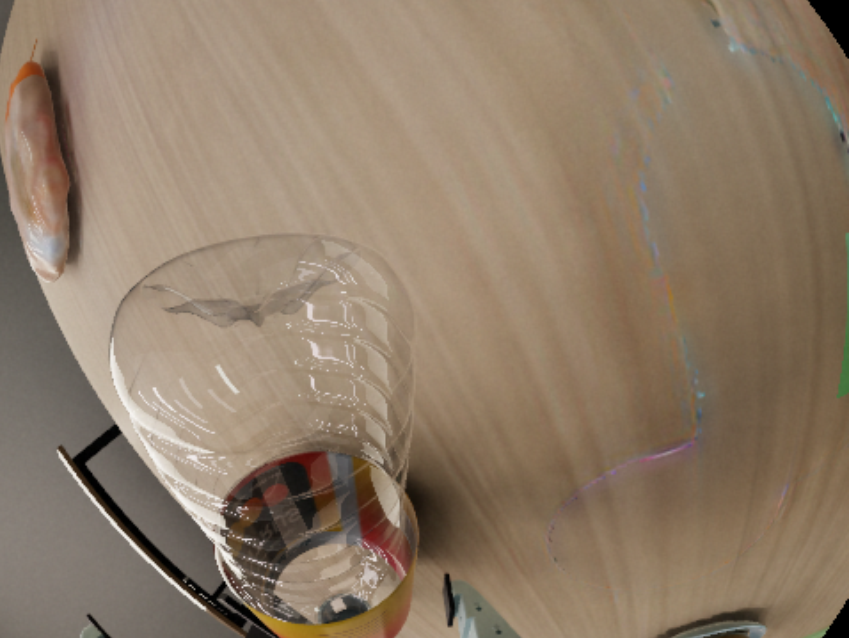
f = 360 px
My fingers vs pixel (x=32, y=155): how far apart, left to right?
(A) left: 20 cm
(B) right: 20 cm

(A) left: 20 cm

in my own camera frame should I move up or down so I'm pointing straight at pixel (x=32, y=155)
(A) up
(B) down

(A) up

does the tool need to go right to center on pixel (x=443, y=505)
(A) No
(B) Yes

(B) Yes

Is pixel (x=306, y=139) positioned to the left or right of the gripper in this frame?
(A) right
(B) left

(B) left

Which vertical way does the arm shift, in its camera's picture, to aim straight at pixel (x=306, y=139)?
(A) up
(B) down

(A) up

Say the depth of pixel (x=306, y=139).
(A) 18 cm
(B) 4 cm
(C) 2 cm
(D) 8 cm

(D) 8 cm

